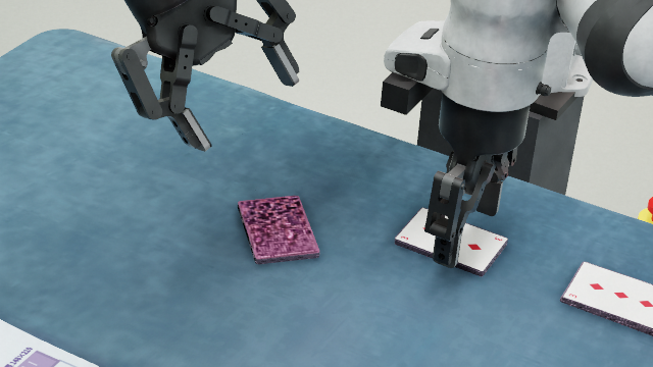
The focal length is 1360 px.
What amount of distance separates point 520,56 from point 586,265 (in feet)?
0.798

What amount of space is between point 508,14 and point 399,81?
0.126 m

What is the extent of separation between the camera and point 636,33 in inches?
39.15

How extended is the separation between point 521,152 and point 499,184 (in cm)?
24.1

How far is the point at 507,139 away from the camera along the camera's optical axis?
3.745ft

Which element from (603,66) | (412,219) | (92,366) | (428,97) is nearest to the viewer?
(603,66)

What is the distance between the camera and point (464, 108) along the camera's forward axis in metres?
1.127

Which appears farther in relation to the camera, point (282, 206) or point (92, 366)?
point (282, 206)

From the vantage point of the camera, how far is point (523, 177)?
4.914ft

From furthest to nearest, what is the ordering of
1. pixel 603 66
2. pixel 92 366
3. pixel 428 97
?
pixel 428 97
pixel 92 366
pixel 603 66

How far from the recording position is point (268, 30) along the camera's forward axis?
1082mm

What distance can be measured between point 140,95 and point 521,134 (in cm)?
33.0

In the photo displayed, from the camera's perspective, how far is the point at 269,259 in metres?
1.221

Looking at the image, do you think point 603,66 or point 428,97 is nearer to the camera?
point 603,66

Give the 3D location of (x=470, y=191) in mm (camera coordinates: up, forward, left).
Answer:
(-7, 1179, -125)

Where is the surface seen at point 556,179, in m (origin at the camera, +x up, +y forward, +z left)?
(0.004, 1.594, -0.270)

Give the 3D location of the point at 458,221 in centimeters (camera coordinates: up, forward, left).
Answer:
(-3.3, 117.2, -11.4)

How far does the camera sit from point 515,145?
3.783ft

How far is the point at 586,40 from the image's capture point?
3.341ft

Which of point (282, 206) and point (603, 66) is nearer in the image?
point (603, 66)

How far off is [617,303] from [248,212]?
0.347 metres

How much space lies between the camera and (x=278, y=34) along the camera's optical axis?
3.559 feet

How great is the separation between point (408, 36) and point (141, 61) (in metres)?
0.247
